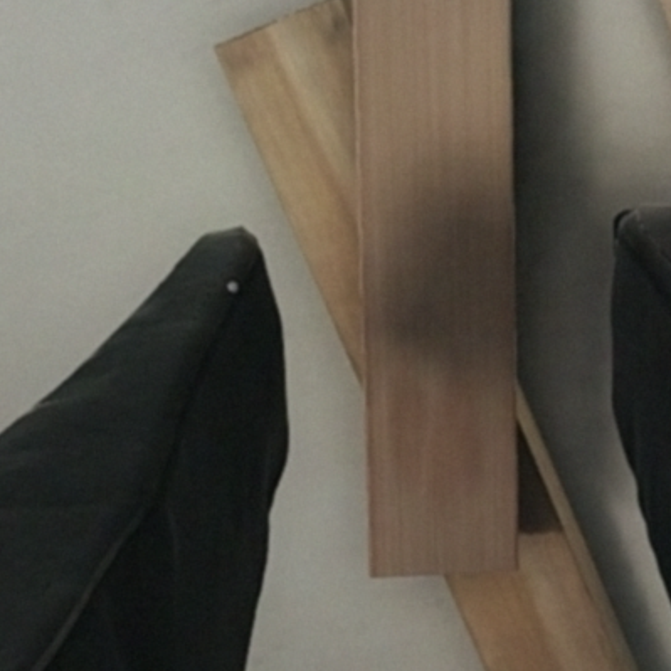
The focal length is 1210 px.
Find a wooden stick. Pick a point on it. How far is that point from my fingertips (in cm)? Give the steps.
Where the fingertips would meet: at (447, 289), depth: about 12.2 cm
Wooden stick: at (434, 273), depth: about 13.9 cm
Forward = object depth - fingertip depth = 13.9 - 12.2 = 1.7 cm
Right of the fingertips: about -0.2 cm
Down from the fingertips: about 0.0 cm
Distance = sqrt(forward^2 + right^2 + down^2) = sqrt(1.7^2 + (-0.2)^2 + 0.0^2) = 1.7 cm
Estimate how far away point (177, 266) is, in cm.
10.6
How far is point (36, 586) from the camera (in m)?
0.061
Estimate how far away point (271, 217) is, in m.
0.157
